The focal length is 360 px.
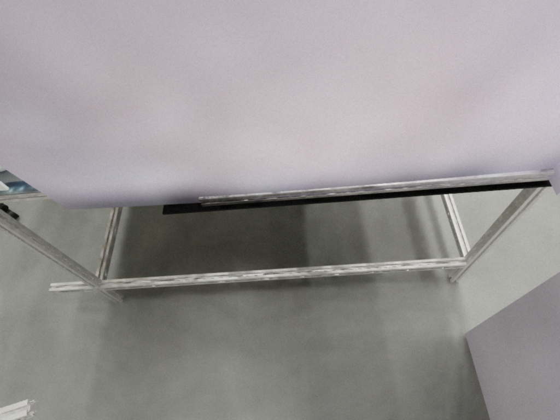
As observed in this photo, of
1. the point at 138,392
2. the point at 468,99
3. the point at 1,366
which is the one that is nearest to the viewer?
the point at 468,99

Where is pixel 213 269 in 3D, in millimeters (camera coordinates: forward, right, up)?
(1485, -274, -243)

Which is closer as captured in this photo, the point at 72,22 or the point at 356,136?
the point at 72,22

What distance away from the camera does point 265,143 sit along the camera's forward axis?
24.98 inches

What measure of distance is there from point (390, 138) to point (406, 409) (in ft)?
3.14

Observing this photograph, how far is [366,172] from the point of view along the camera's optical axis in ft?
2.40

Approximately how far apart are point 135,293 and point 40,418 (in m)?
0.50

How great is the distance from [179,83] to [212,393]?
1099mm

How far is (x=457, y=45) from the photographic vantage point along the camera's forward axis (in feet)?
1.58

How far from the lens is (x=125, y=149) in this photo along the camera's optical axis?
62.7 centimetres

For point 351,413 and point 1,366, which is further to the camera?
point 1,366

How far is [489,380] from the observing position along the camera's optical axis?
1.12 m

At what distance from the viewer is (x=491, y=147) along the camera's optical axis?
0.68 meters

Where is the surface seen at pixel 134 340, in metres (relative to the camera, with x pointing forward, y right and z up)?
(1.366, -0.548, -0.490)

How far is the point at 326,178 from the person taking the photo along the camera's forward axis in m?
0.74

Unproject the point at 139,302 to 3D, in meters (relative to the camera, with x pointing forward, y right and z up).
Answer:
(1.442, -0.557, -0.366)

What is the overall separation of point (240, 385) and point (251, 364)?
0.246ft

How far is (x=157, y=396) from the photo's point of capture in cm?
125.8

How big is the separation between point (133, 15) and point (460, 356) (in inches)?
52.84

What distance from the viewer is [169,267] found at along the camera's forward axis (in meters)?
1.51

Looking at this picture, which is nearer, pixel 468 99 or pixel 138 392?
pixel 468 99

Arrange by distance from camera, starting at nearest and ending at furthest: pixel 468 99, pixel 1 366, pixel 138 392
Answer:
pixel 468 99, pixel 138 392, pixel 1 366

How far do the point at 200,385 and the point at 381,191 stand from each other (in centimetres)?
94.7
